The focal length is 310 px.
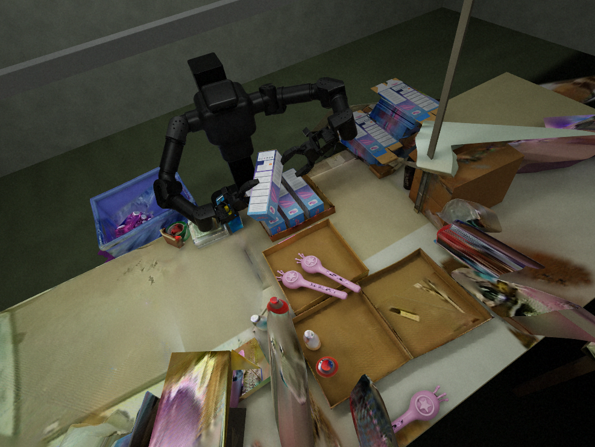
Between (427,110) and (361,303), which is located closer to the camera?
(361,303)

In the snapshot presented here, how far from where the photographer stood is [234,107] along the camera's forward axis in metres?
1.394

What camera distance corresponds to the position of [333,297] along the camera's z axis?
1.283 metres

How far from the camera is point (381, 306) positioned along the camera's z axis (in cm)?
127.0

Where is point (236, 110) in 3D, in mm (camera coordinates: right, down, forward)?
(-292, -537, 1452)

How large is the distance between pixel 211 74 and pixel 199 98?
14.3 centimetres

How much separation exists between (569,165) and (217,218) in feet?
5.975

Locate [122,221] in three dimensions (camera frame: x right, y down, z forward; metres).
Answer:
(-1.105, -0.015, 1.933)

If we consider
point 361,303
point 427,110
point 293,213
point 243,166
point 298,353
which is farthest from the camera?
point 243,166

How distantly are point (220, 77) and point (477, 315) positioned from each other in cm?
158.5

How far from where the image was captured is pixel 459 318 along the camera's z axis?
1203 millimetres

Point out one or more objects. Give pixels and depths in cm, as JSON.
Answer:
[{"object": "cardboard tray", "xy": [418, 288], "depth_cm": 129.8}, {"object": "stacked flat cartons", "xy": [372, 136], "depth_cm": 177.2}, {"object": "pink plastic wand", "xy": [288, 279], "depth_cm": 132.9}, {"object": "toy wand box", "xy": [271, 177], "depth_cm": 136.8}]

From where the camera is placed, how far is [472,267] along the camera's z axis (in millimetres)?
1315

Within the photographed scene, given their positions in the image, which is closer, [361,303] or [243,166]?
[361,303]

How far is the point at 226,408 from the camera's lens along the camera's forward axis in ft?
3.001

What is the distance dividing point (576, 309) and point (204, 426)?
133.2cm

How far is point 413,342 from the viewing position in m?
1.170

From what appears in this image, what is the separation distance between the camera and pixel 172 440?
2.816 feet
